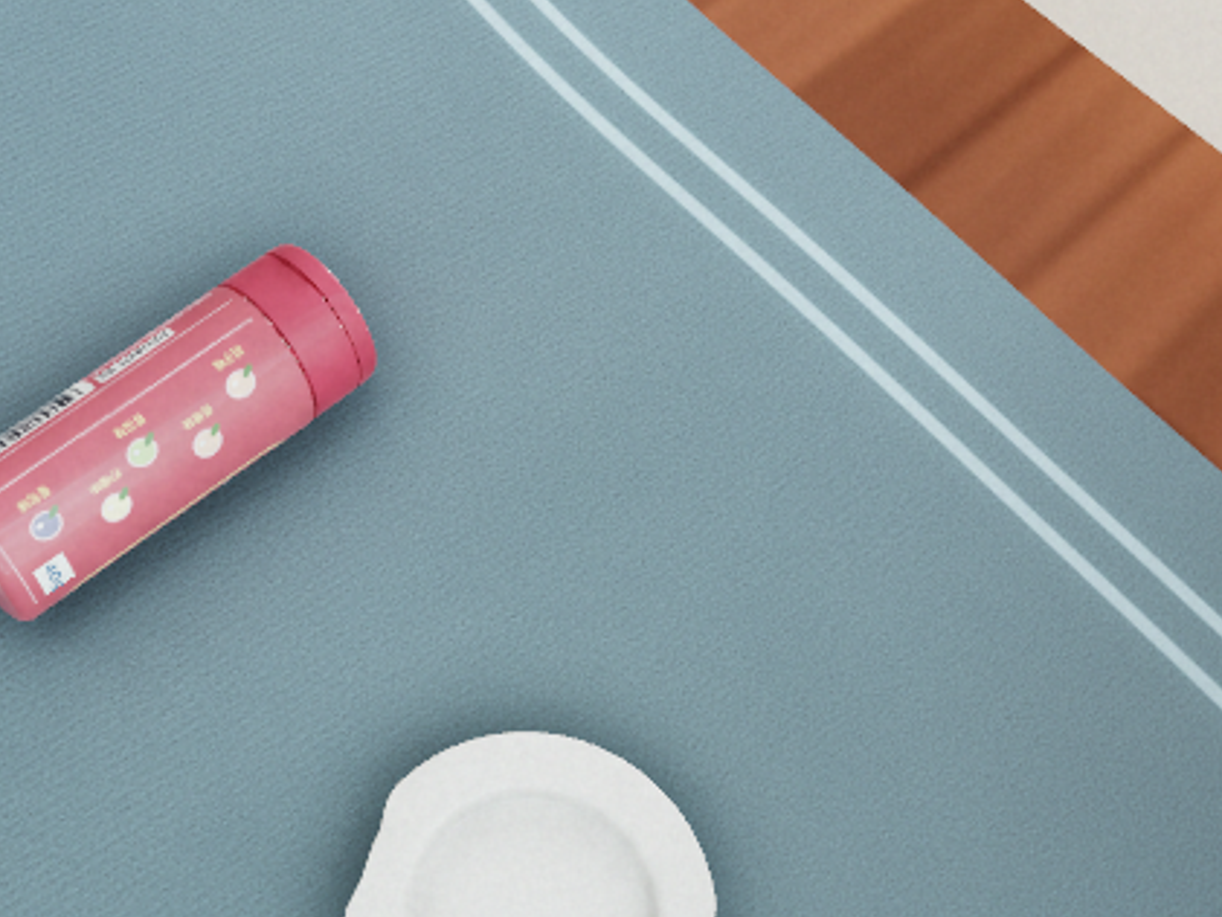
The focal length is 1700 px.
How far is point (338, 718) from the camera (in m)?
0.342
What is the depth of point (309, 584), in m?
0.353
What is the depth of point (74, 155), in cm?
39.1
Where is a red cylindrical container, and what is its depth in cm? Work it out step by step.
Position in the image: (24, 503)
Edges: (75, 383), (171, 519)
Apparent size = √((171 − 75)² + (519 − 383)²) = 166 px
Real size ≈ 3.3 cm
Depth = focal length × real size ÷ apparent size = 1700 × 3.3 ÷ 166 = 33.8 cm
